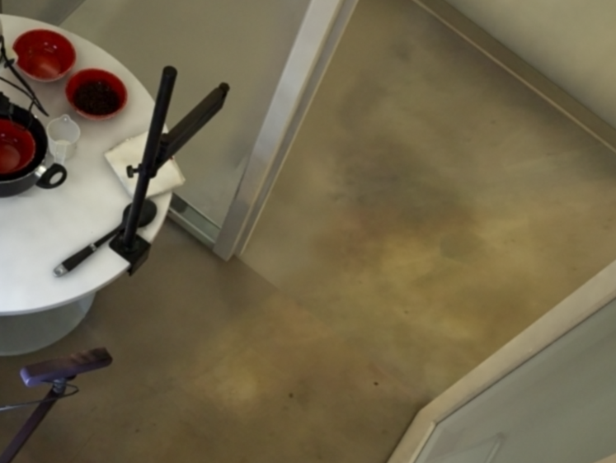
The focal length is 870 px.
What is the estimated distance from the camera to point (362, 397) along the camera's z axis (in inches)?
119.96

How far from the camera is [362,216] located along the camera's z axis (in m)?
3.422

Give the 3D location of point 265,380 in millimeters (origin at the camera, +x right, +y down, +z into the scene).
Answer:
(-148, 512, 2976)

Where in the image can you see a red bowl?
[44,59]

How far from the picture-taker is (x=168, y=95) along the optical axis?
67.54 inches

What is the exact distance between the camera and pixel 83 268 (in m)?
2.203

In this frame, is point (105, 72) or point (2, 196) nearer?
point (2, 196)

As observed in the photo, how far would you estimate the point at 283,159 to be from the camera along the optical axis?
2.637m

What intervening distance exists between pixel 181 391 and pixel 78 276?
81.6cm

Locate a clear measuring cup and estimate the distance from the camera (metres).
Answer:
(63, 142), 2.360 metres

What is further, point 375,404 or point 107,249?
point 375,404

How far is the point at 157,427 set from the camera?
9.162 ft

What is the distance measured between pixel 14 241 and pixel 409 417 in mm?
1537

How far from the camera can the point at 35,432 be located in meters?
2.679

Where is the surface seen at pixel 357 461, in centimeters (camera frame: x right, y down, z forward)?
(16.9, 78.7, 292.5)

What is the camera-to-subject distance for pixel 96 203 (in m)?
2.302

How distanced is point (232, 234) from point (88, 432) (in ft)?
2.635

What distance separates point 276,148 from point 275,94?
8.41 inches
